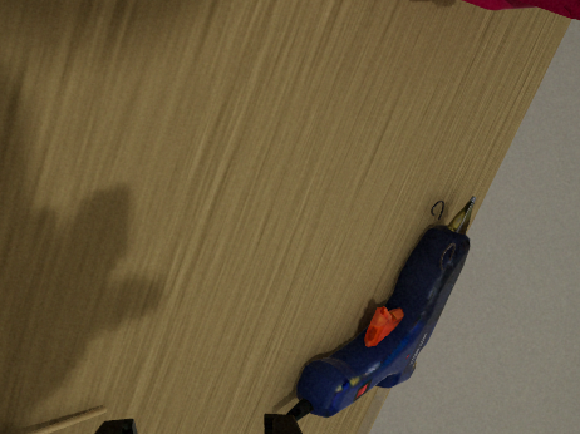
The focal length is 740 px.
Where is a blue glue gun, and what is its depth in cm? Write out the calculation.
Position in the image: (316, 394)
Edges: (328, 417), (463, 207)
Apparent span = √((463 − 328)² + (417 − 207)²) = 250 px
Real span ≈ 15.8 cm
Distance from the camera = focal length × real span ÷ apparent span = 740 × 15.8 ÷ 250 = 46.8 cm
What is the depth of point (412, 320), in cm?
47.5
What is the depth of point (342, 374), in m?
0.430
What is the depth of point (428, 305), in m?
0.473
